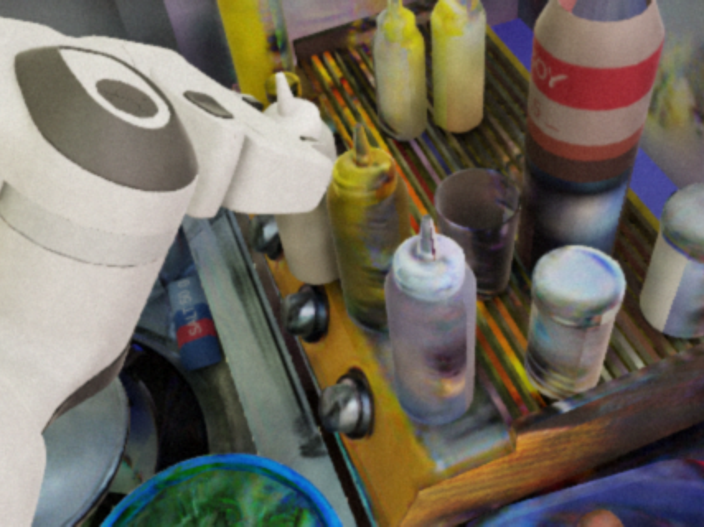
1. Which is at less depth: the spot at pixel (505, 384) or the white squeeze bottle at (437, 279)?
It's the white squeeze bottle at (437, 279).
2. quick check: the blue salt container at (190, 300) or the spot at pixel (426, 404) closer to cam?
The nearer one is the spot at pixel (426, 404).
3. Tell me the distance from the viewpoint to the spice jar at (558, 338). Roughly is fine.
Approximately 58 centimetres.
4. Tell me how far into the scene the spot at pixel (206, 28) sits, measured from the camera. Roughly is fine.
Roughly 103 centimetres.
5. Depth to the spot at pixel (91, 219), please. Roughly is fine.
I'd say 38 centimetres.
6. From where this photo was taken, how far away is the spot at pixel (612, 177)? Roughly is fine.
The camera is 61 centimetres from the spot at pixel (612, 177).
